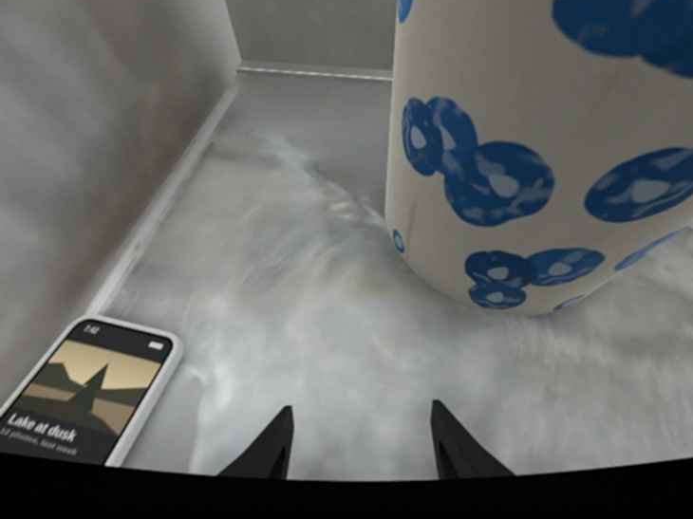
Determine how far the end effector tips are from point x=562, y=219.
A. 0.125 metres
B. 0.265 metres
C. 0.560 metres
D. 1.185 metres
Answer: A
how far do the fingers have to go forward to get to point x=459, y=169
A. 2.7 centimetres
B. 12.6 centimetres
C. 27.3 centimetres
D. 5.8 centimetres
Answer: D
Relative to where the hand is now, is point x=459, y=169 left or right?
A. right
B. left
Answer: A
